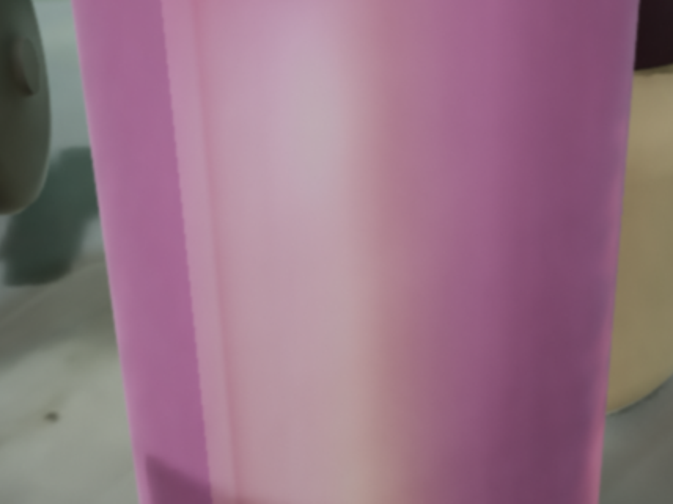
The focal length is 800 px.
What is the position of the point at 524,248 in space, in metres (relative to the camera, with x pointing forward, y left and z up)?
(0.071, -0.017, 0.000)

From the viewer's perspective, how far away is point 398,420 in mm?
77

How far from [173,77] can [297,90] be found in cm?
1.1

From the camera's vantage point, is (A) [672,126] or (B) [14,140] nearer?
(A) [672,126]

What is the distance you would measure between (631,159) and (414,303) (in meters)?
0.08

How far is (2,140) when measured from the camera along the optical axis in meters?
0.19

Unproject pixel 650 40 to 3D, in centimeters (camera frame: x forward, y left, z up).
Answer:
(13.1, -5.3, 3.6)

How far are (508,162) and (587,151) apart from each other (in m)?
0.01

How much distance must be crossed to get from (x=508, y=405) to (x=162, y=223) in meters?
0.04

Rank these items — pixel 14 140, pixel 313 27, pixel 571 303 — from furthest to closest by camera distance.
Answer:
pixel 14 140 > pixel 571 303 > pixel 313 27

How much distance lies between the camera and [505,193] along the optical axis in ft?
0.22

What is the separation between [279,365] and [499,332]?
2.1cm

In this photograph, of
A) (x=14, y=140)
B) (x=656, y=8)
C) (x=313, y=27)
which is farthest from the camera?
(x=14, y=140)

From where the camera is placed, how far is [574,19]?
2.48 inches

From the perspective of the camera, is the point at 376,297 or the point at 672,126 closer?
the point at 376,297

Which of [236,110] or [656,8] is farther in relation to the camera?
[656,8]

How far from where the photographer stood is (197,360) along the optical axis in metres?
0.08

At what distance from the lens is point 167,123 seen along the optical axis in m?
0.07

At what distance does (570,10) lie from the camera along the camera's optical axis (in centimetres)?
6.2

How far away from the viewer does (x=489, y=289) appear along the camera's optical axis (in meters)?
0.07

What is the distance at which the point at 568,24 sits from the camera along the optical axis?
63 millimetres

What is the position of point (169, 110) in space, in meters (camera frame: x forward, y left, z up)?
(0.067, 0.014, 0.012)
